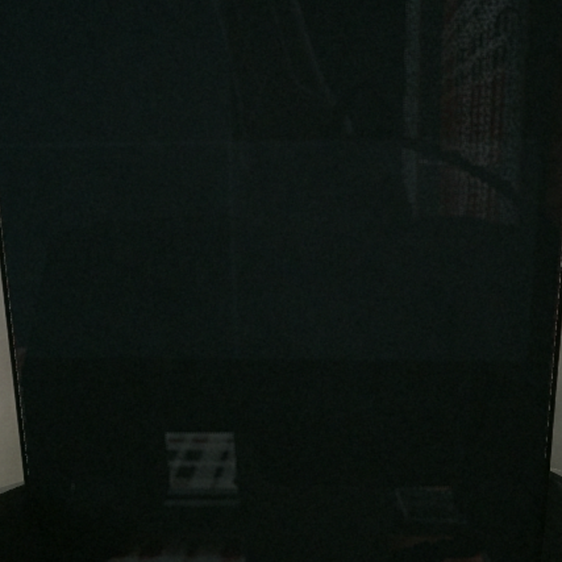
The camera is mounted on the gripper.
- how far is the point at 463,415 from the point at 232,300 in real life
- Taking depth into account, the point at 232,300 and the point at 463,415 are 3.4 cm apart.
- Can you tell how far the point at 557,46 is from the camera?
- The point at 557,46 has a depth from the camera of 6.2 cm.
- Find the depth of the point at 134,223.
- From the lens, the point at 134,223 is about 7.1 cm away.
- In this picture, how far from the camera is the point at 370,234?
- By my estimate, the point at 370,234 is 6.9 cm from the camera.
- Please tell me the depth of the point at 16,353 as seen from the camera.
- The point at 16,353 lies at roughly 7.6 cm from the camera.
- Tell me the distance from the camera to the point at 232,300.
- The distance from the camera to the point at 232,300 comes out to 7.2 cm.
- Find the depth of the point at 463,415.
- The point at 463,415 lies at roughly 7.4 cm from the camera.
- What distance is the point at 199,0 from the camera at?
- The distance between the lens and the point at 199,0 is 6.3 cm.
